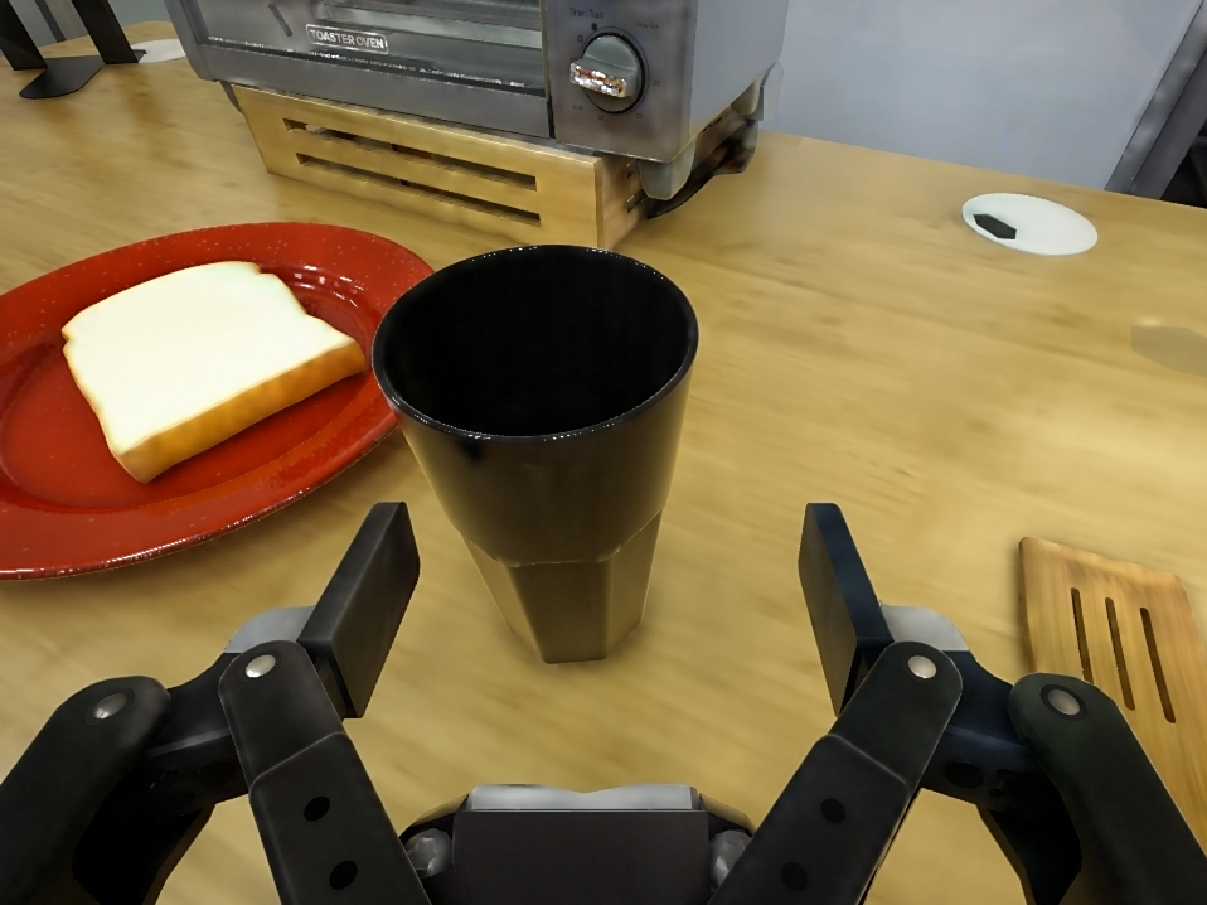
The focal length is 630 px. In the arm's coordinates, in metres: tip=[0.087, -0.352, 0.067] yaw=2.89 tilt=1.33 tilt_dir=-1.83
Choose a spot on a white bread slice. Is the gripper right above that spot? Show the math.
White bread slice: pixel (194, 391)
Going straight down, the gripper lands at: (613, 547)
Offset right in the picture ≈ -0.195 m
Offset up in the picture ≈ 0.120 m
Picture right, in the arm's axes = (cos(yaw), sin(yaw)) = (cos(2.89), sin(2.89)) = (-0.969, 0.249)
Picture up, in the arm's axes = (-sin(yaw), cos(yaw)) = (-0.249, -0.969)
Move = offset right · picture right + offset up · picture up = -0.195 · (-0.969, 0.249) + 0.120 · (-0.249, -0.969) = (0.159, -0.165) m
Target = tip + move = (0.087, -0.352) + (0.159, -0.165) = (0.246, -0.517) m
Distance to move = √(0.159² + (-0.165)²) = 0.229 m
Lined up (within 0.02 m)? 0.229 ≥ 0.02, so no
